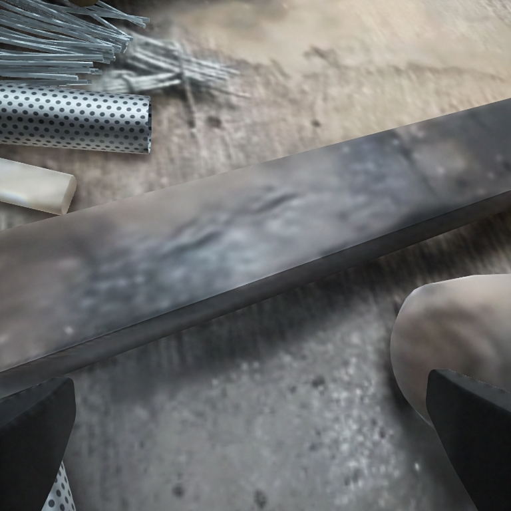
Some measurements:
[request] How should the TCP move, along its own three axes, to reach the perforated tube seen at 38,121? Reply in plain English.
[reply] Roughly 10.6 centimeters left, 7.1 centimeters up and 16.4 centimeters forward.
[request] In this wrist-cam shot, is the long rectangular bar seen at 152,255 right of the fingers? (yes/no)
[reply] No
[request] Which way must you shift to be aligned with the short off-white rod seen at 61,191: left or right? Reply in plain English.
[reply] Left.
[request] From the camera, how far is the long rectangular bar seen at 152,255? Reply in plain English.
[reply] Its depth is about 21.0 centimeters.
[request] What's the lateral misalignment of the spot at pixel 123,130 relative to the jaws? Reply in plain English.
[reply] It comes to 6.2 centimeters left.
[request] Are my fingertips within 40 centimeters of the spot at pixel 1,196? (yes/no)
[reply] Yes
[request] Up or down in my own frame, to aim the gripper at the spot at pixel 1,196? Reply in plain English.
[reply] To aim directly at the spot at pixel 1,196, the end effector must shift, in its own frame, up.
